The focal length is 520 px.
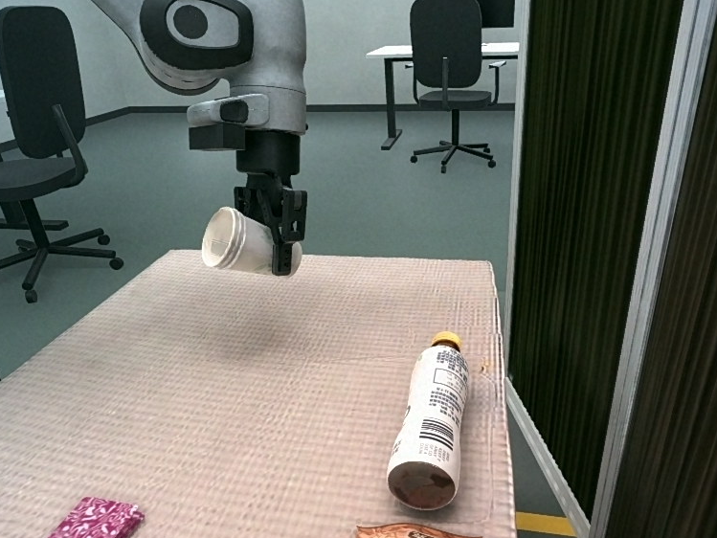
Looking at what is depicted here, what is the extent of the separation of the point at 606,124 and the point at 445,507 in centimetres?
68.1

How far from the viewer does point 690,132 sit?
65.3 cm

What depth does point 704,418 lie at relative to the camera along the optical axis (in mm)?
594

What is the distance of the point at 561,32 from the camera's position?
96.0cm

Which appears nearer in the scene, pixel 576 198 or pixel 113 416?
pixel 113 416

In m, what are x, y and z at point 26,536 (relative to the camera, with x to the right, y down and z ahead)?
(-0.286, 0.232, 0.486)

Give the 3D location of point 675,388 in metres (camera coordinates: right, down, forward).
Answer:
(0.435, 0.164, 0.681)

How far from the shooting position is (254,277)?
35.51 inches

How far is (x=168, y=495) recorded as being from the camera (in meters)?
0.509

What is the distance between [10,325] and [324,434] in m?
2.099

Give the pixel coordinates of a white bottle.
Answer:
(410,469)

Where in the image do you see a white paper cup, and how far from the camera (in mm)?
(263, 264), 639 mm

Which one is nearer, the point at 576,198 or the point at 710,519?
the point at 710,519

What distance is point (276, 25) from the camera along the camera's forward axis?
0.586 metres

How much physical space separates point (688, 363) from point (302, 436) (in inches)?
19.47

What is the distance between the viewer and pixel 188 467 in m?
0.537

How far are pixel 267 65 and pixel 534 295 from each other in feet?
2.903

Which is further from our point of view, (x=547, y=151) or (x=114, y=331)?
(x=547, y=151)

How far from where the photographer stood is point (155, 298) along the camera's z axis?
0.863 meters
